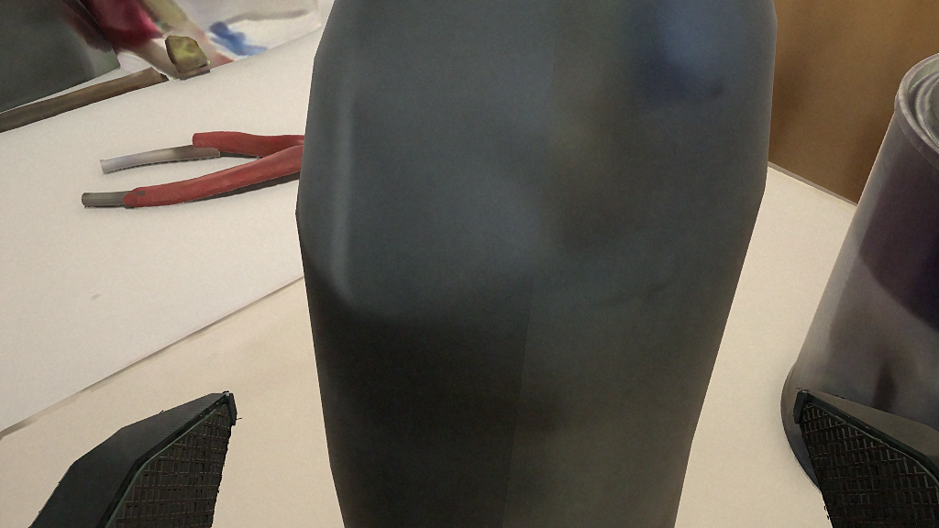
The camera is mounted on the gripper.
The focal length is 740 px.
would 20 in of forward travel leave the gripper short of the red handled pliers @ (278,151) no
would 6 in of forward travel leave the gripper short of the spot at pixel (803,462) no
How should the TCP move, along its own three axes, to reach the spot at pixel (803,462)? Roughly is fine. 12 cm to the right, 12 cm down, 12 cm forward
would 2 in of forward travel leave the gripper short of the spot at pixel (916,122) yes
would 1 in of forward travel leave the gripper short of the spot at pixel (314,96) no
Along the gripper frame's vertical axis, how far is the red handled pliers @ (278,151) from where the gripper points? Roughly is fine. 7 cm down
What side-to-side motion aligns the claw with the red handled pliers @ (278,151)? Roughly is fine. 12 cm to the left
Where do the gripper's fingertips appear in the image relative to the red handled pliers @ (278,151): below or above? below
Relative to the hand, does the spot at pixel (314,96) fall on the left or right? left
